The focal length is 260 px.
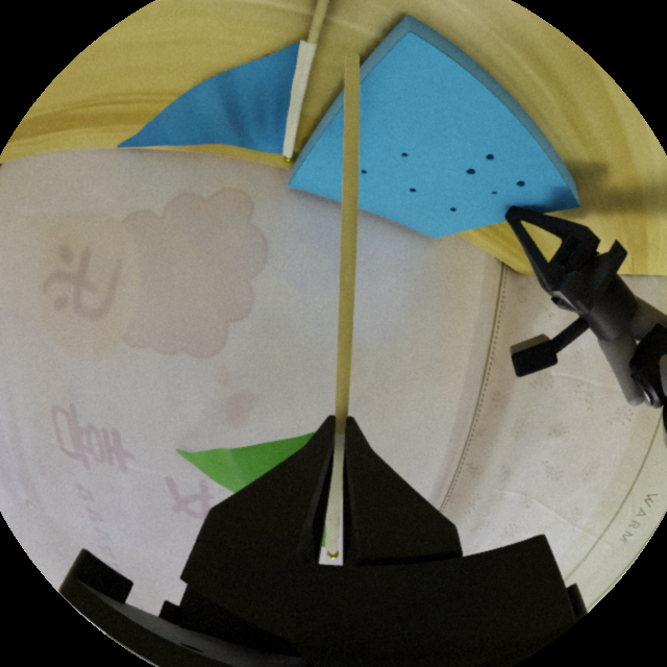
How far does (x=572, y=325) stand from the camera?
0.527 ft

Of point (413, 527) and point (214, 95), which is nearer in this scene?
point (413, 527)

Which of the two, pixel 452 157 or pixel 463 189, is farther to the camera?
pixel 463 189

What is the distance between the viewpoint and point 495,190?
165 mm

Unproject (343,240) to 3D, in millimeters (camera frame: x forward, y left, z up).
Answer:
(82, -3, 31)

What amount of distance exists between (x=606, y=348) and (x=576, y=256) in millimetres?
85

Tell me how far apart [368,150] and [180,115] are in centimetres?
16.4

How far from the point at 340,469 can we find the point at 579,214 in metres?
0.330

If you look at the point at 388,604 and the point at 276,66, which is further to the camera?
the point at 276,66

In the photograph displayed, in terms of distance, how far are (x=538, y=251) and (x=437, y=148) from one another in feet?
0.393

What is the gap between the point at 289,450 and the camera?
132 mm

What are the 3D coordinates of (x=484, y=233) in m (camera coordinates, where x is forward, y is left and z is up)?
(0.306, -0.212, 0.140)

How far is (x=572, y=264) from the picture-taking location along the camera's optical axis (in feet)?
0.463

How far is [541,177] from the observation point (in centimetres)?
12.5

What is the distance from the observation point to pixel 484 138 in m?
0.113

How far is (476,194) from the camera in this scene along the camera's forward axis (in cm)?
18.2

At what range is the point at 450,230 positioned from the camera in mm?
273
